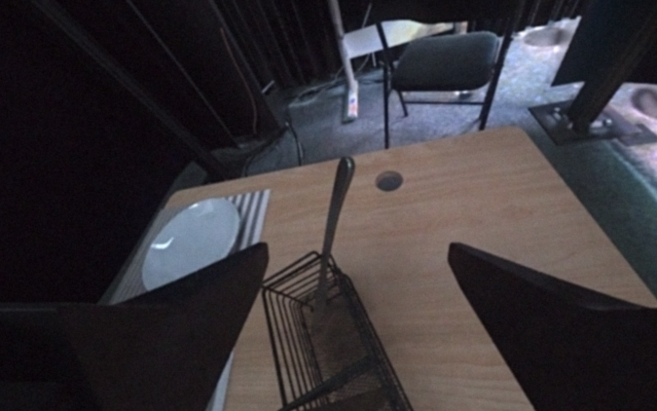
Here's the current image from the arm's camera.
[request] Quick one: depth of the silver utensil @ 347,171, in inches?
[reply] Approximately 6.3 inches.
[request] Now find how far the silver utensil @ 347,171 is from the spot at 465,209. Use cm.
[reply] Approximately 26.6 centimetres.
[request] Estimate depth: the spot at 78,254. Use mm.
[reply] Approximately 999 millimetres.
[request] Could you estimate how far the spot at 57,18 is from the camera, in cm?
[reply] Approximately 84.8 centimetres.
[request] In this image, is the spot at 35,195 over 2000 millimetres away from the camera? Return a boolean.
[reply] False
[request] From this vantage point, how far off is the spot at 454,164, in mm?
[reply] Approximately 384 millimetres.
